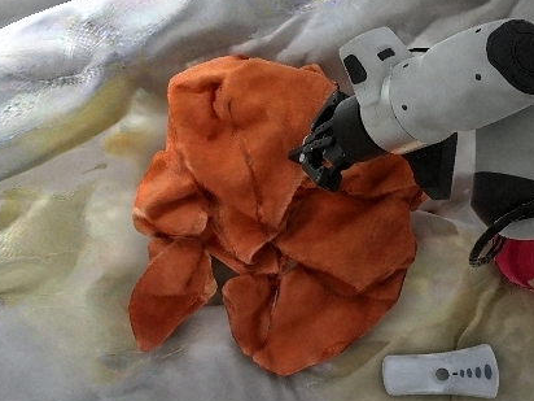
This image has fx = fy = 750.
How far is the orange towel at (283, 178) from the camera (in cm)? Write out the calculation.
Physical span ≈ 38.9 cm
Endpoints: (252, 360), (303, 66)
Apparent span = sqrt((303 - 252)^2 + (360 - 66)^2) = 298 px
Distance = focal length * physical span / apparent span = 750 * 38.9 / 298 = 97.9 cm
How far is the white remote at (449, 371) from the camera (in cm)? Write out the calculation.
Physical span ≈ 13.3 cm
Endpoints: (382, 371), (497, 371)
Apparent span = 497 - 382 = 115 px
Distance = focal length * physical span / apparent span = 750 * 13.3 / 115 = 86.7 cm
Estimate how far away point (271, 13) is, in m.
1.10
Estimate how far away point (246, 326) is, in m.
0.96
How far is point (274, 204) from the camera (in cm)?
96.6
